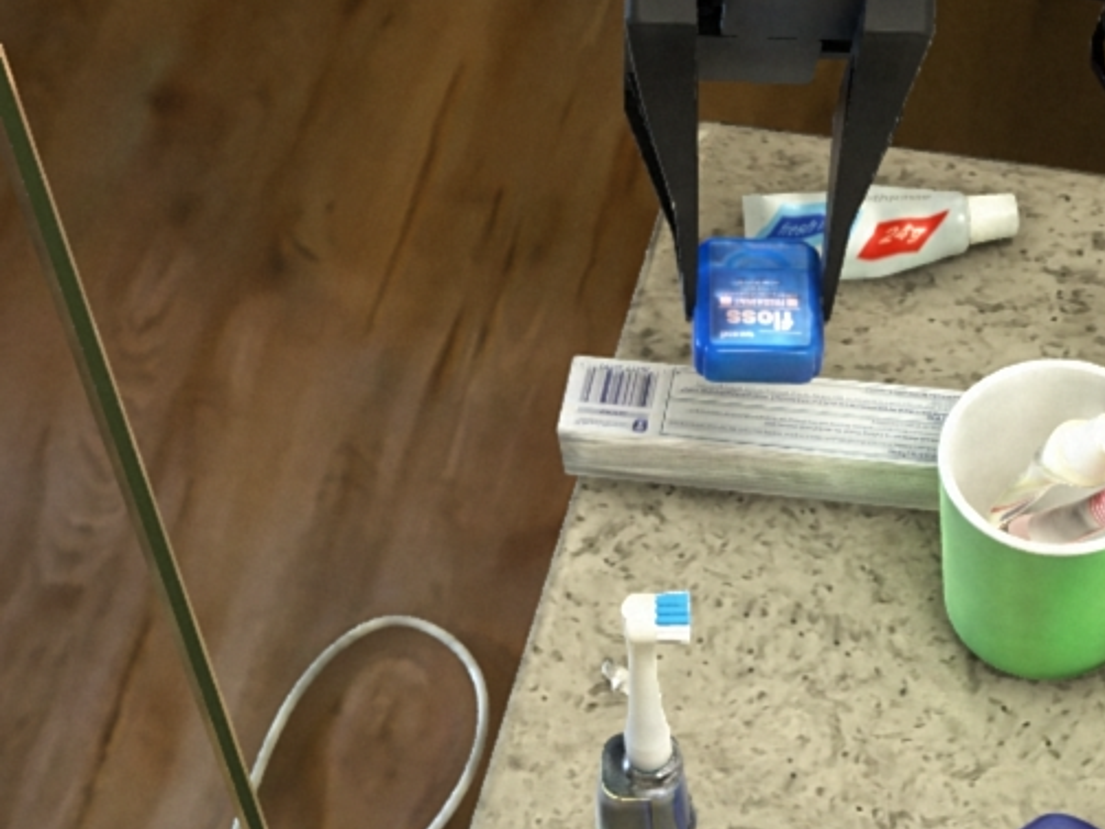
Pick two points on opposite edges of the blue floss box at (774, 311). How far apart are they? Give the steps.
Actual size ~ 4.0 cm
Opposite edges: (694, 311), (821, 311)
Apparent size = 821 - 694 = 127 px
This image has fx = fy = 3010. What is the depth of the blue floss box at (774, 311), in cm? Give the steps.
Depth = focal length * actual size / apparent size = 3010 * 4.0 / 127 = 94.8 cm
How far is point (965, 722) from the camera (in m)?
1.011
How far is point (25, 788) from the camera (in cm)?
200.3
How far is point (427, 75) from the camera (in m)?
2.357
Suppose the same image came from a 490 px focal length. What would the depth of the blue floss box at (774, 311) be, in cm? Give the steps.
Depth = focal length * actual size / apparent size = 490 * 4.0 / 127 = 15.4 cm
